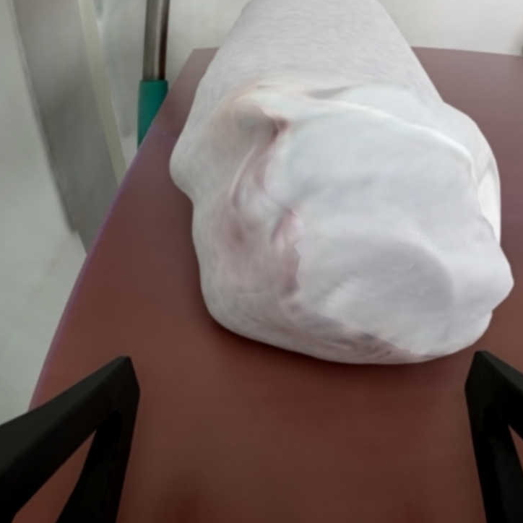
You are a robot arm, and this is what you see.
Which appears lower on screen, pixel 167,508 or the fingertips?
pixel 167,508
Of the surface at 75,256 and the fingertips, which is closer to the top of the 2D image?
the surface at 75,256
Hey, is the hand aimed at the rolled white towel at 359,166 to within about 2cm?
no
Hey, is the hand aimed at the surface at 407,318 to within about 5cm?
yes
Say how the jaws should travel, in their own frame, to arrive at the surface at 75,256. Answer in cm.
left: 25.2cm; down: 15.3cm; forward: 31.8cm
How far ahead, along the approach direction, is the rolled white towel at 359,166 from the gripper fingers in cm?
3.0cm
